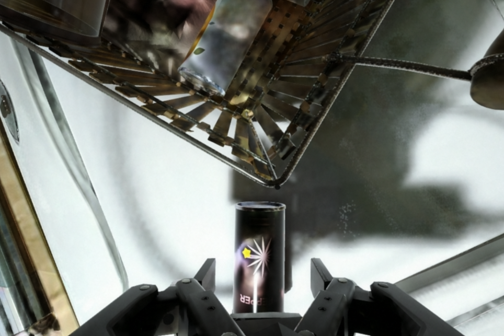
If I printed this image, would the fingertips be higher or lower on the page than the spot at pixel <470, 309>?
higher
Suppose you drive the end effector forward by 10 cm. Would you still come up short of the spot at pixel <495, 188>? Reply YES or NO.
NO
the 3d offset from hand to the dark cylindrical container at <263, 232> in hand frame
right by 0.0 cm / up by 2.4 cm / forward by 0.7 cm
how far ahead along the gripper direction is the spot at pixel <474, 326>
3.1 cm
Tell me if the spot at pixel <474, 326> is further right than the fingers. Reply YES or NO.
YES
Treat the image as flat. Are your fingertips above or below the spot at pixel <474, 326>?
above
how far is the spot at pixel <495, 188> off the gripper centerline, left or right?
right by 21.0 cm
